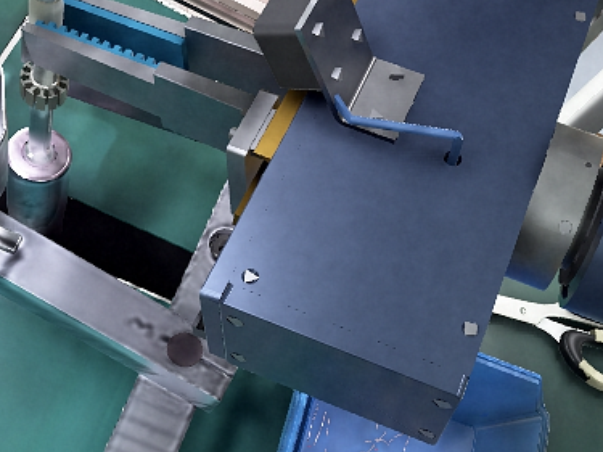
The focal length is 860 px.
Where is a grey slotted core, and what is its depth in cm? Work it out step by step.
Location: (37, 95)
Edge pixels: (19, 79), (65, 99)
Apparent span = √((65 - 19)² + (99 - 79)²) = 50 px
Actual span ≈ 1.8 cm
Distance from the camera = focal length × actual span / apparent span = 860 × 1.8 / 50 = 31.0 cm
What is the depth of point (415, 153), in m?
0.25
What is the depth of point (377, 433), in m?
0.44
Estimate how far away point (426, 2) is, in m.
0.28
